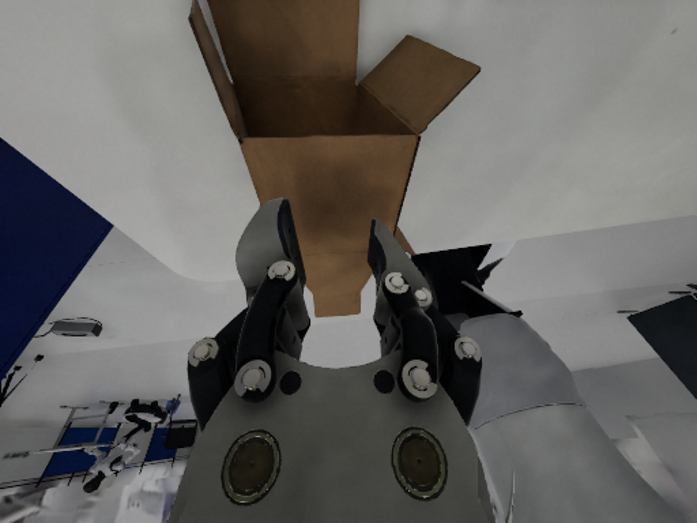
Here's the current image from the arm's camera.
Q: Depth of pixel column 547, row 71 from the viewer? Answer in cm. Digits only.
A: 15.3
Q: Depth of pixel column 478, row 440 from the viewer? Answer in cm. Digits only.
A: 45.9
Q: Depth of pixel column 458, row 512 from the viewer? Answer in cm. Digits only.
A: 4.9
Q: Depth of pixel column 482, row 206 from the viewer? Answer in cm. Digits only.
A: 24.5
